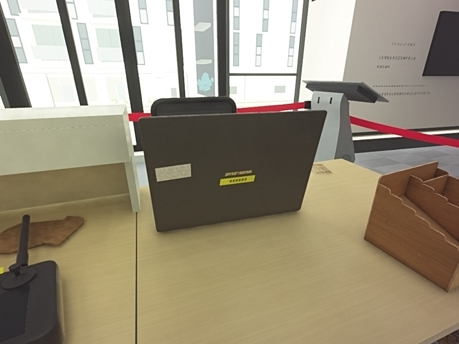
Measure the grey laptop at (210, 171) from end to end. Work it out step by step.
Actual span ≈ 32.4 cm
Edges: (147, 174), (311, 167)
Span in the image = √((311 − 147)² + (174 − 167)²) = 164 px
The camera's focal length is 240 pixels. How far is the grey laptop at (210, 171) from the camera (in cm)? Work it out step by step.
Distance from the camera = focal length × actual span / span in the image = 240 × 32.4 / 164 = 47.4 cm
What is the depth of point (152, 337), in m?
0.293
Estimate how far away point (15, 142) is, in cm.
39.5
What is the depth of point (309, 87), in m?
1.566
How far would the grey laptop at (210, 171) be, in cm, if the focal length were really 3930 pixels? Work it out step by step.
Distance from the camera = focal length × actual span / span in the image = 3930 × 32.4 / 164 = 776.4 cm
